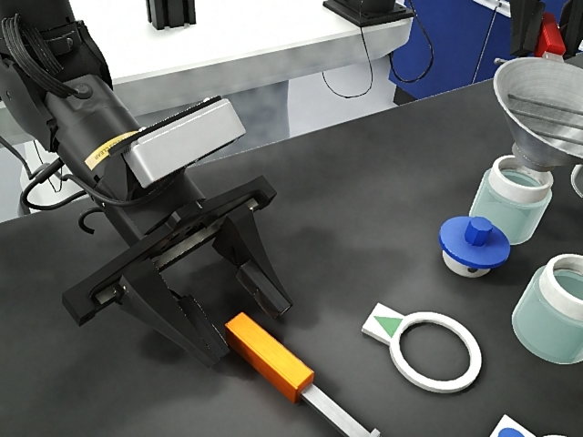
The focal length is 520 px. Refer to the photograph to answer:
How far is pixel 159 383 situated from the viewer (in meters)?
0.328

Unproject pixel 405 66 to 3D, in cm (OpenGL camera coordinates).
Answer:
(43.4, 57.9, -197.8)

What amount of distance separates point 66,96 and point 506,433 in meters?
0.337

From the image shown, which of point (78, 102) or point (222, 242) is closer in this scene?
point (78, 102)

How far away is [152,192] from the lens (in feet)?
1.065

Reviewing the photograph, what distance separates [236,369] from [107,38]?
0.542 m

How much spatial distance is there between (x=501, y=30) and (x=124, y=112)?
1519 mm

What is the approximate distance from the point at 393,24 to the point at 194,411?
0.681 metres

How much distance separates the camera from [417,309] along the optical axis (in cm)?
38.5

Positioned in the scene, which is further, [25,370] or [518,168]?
[518,168]

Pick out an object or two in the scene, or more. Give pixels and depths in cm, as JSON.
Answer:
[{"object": "triangle tag", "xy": [382, 322], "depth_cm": 36.7}, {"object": "sieve", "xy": [536, 113], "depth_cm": 41.0}, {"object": "cap", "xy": [463, 251], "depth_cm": 39.6}]

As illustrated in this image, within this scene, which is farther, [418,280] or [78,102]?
[418,280]

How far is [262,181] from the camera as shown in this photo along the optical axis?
0.390 meters

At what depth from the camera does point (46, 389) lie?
32.0cm

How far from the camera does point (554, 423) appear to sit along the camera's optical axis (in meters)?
0.324

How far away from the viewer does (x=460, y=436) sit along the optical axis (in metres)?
0.314

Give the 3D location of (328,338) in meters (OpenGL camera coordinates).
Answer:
(0.026, -0.083, -0.361)

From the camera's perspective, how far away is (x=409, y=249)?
43.0 centimetres
